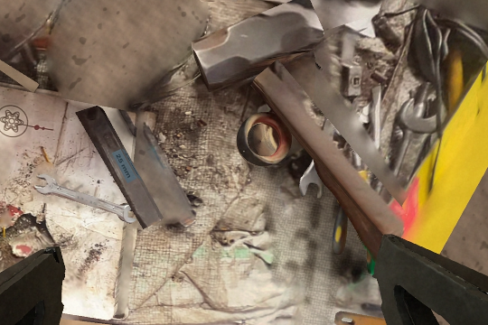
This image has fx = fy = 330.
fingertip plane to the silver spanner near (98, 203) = 22.3 centimeters
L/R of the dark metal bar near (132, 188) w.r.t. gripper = left
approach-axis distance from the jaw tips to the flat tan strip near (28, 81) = 30.8 centimeters
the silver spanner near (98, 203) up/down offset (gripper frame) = down by 14.1 centimeters
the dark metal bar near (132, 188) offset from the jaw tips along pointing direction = 21.8 centimeters
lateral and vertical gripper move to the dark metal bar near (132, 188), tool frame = left by 8.0 centimeters and down by 11.8 centimeters
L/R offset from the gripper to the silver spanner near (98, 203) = left by 12.0 centimeters
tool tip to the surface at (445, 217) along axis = 13.8 centimeters
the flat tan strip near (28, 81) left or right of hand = left
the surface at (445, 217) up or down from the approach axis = down
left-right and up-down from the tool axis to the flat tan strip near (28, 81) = left by 20.3 centimeters and down by 3.2 centimeters
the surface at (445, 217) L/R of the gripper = right
